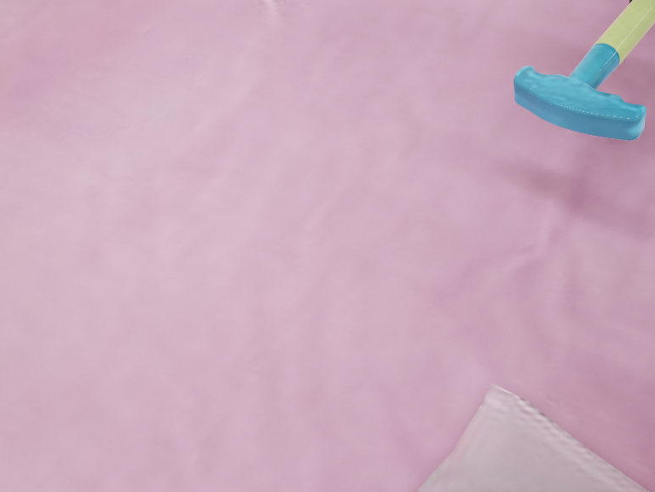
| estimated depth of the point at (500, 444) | 428 mm |
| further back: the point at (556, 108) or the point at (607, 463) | the point at (556, 108) |
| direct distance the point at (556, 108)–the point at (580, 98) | 13 mm |
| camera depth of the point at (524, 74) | 519 mm |
